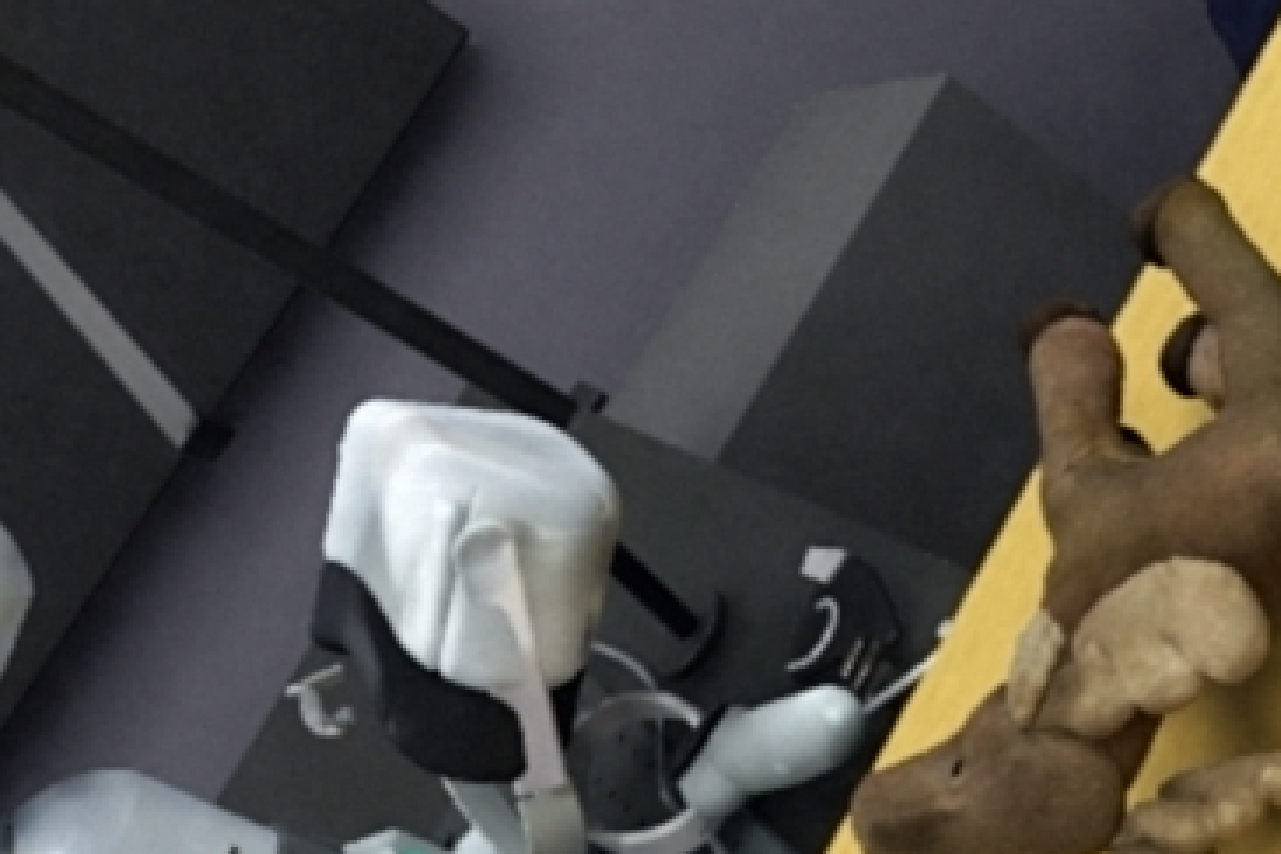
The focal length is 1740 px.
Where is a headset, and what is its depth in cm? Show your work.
Position in the image: (509, 537)
Endpoints: (444, 780), (479, 411)
Size in the image = √((479 - 444)² + (780 - 411)²) = 371 px
True size ≈ 16.7 cm
Distance from the camera = focal length × true size / size in the image = 1740 × 16.7 / 371 = 78.3 cm
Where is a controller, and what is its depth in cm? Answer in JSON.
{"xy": [736, 747], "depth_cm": 78.3}
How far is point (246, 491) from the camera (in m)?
2.02
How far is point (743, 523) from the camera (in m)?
1.02
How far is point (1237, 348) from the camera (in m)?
0.51
